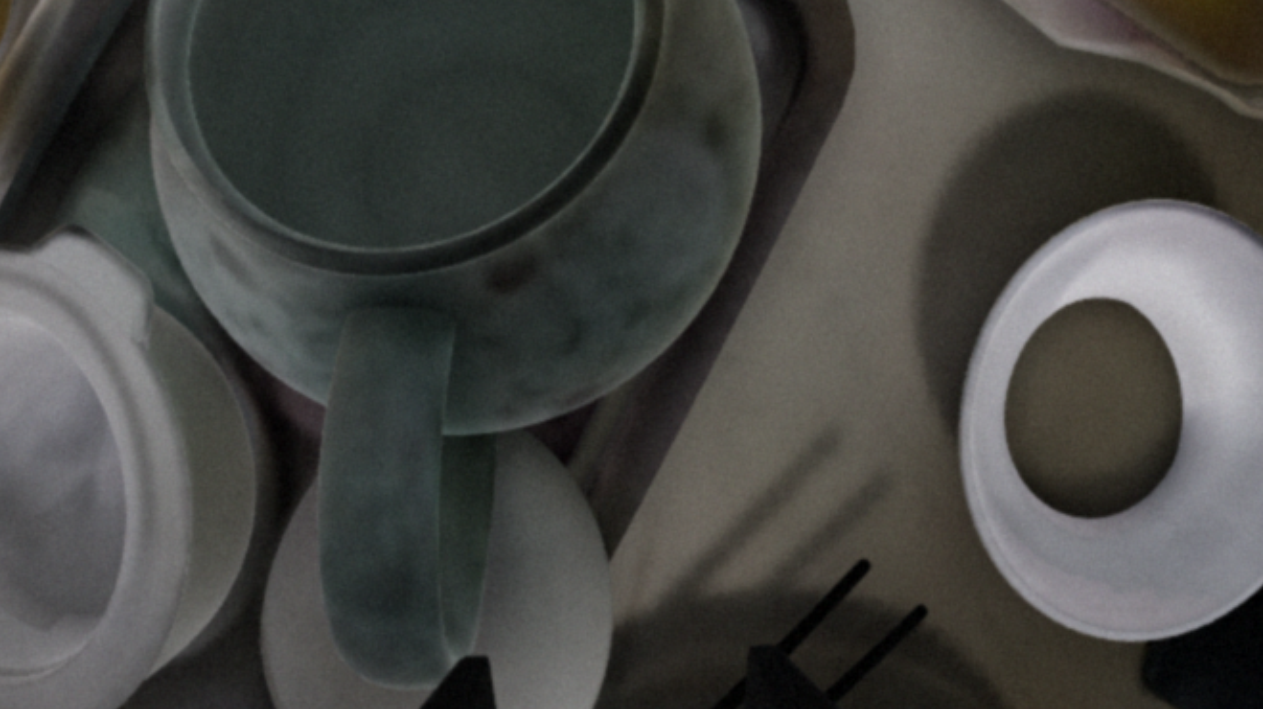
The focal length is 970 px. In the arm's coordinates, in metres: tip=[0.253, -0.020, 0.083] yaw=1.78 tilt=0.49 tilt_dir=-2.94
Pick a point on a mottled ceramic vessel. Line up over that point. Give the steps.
Mottled ceramic vessel: at (401, 154)
Going straight down, the gripper lands at: (610, 547)
Offset right in the picture ≈ -0.053 m
Offset up in the picture ≈ 0.102 m
Picture right, in the arm's axes = (cos(yaw), sin(yaw)) = (cos(1.78), sin(1.78)) = (-0.208, 0.978)
Picture up, in the arm's axes = (-sin(yaw), cos(yaw)) = (-0.978, -0.208)
Move = offset right × picture right + offset up × picture up = -0.053 × (-0.208, 0.978) + 0.102 × (-0.978, -0.208) = (-0.089, -0.073) m
Goal = tip + move = (0.253, -0.020) + (-0.089, -0.073) = (0.164, -0.093) m
Length of the move = √((-0.089)² + (-0.073)²) = 0.115 m
Lined up before the move (within 0.02 m)? 0.115 ≥ 0.02, so no
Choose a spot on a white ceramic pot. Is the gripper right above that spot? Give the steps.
White ceramic pot: at (16, 531)
Going straight down, the gripper lands at: (610, 547)
Offset right in the picture ≈ -0.172 m
Offset up in the picture ≈ 0.001 m
Picture right, in the arm's axes = (cos(yaw), sin(yaw)) = (cos(1.78), sin(1.78)) = (-0.208, 0.978)
Picture up, in the arm's axes = (-sin(yaw), cos(yaw)) = (-0.978, -0.208)
Move = offset right × picture right + offset up × picture up = -0.172 × (-0.208, 0.978) + 0.001 × (-0.978, -0.208) = (0.035, -0.168) m
Goal = tip + move = (0.253, -0.020) + (0.035, -0.168) = (0.288, -0.188) m
Length of the move = √(0.035² + (-0.168)²) = 0.172 m
Lined up (within 0.02 m)? 0.172 ≥ 0.02, so no
